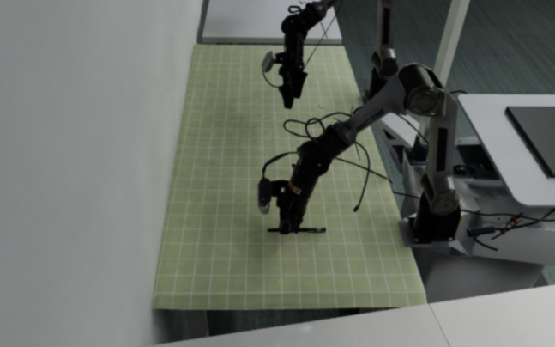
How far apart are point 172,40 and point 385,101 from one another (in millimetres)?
739

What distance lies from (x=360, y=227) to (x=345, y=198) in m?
0.106

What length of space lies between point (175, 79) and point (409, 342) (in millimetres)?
960

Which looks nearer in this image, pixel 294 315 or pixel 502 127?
pixel 502 127

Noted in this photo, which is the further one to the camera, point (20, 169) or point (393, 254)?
point (393, 254)

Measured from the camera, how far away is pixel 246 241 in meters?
1.182

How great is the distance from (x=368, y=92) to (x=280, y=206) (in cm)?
71.9

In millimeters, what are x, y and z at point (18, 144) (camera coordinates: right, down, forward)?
(-240, -27, 456)

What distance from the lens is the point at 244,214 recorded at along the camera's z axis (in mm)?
1253

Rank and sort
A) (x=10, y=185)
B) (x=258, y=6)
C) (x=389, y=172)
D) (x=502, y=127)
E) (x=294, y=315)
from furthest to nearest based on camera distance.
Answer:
(x=389, y=172) > (x=258, y=6) > (x=294, y=315) > (x=502, y=127) > (x=10, y=185)

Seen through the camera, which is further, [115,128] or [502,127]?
[502,127]

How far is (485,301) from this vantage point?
1072 mm

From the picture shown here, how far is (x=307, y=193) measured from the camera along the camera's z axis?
42.22 inches

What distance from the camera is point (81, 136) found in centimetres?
63.0

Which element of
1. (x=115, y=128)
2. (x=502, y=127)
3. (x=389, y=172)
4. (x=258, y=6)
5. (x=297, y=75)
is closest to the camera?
(x=115, y=128)

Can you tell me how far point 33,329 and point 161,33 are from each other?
2.982 ft

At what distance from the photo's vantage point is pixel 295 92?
1355 mm

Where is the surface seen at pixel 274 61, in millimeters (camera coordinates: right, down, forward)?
(-7, -309, 1369)

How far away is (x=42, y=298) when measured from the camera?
50.0cm

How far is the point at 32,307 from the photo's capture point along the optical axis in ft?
1.562

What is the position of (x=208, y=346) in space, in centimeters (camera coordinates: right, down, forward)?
(-13.8, 34.3, 97.0)

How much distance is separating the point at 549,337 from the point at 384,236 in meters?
0.399

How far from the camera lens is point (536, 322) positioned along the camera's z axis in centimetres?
103.4
